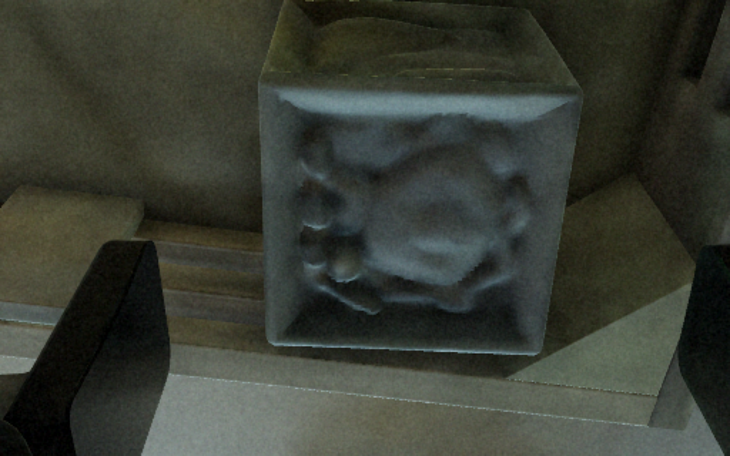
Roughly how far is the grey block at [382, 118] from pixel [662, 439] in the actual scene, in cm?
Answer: 16.0 centimeters.
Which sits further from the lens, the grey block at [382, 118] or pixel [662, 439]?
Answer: Pixel [662, 439].
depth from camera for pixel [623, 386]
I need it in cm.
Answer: 17.0 centimeters.
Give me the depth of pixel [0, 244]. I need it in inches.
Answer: 7.0 inches.
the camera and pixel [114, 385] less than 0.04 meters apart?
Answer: No.
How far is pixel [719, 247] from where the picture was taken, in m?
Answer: 0.110 meters.
